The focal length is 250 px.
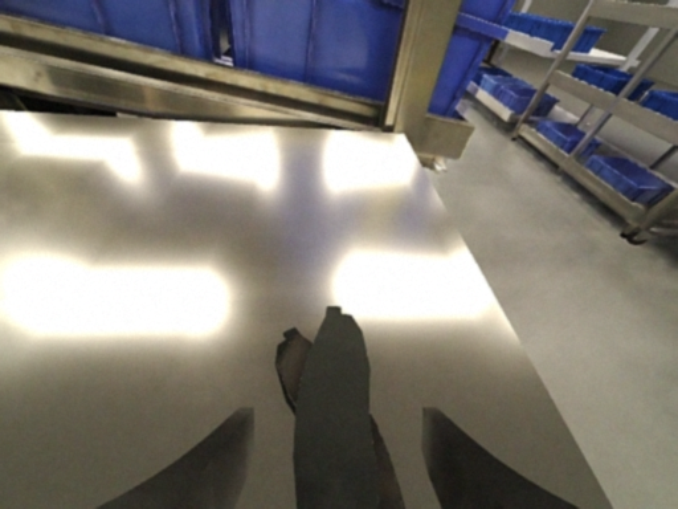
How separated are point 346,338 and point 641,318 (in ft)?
5.97

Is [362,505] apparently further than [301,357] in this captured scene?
No

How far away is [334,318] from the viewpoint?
156 millimetres

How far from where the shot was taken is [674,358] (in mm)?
1077

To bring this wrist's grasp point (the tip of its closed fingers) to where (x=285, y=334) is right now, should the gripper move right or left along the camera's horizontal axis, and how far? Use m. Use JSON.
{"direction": "left", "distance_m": 0.037}

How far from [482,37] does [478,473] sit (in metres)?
0.61

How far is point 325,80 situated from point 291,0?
0.378 ft

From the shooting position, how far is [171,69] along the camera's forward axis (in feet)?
1.20

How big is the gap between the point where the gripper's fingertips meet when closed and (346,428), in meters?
0.01

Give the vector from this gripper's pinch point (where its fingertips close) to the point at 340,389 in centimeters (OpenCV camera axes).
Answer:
(0.1, -0.6, 2.1)

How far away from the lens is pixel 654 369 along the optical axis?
1037 millimetres

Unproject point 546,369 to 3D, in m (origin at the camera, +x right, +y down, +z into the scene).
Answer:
(0.831, 0.459, 0.996)

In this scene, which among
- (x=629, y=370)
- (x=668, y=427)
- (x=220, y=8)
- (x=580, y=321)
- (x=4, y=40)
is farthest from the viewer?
(x=580, y=321)

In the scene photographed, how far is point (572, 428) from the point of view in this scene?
34.01 inches

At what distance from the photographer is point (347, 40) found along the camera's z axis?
0.43 metres

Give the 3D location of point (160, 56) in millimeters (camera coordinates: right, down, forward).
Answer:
(-254, -282, 354)

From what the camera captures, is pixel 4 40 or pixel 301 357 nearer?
pixel 301 357

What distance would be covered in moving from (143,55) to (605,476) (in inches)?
61.05

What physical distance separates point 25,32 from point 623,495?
169.3 cm

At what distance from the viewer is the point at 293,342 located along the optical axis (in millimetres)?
158

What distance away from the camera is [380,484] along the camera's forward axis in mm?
117

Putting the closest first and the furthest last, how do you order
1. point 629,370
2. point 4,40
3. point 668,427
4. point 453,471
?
point 453,471 < point 4,40 < point 668,427 < point 629,370

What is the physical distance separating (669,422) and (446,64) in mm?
1462

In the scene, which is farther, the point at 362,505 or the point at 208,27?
the point at 208,27

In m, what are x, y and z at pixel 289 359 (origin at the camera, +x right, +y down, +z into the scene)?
(-0.030, 0.064, 0.151)

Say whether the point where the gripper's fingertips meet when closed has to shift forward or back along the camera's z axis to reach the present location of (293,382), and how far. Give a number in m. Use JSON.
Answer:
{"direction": "forward", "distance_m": 0.034}

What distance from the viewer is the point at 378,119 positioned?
17.46 inches
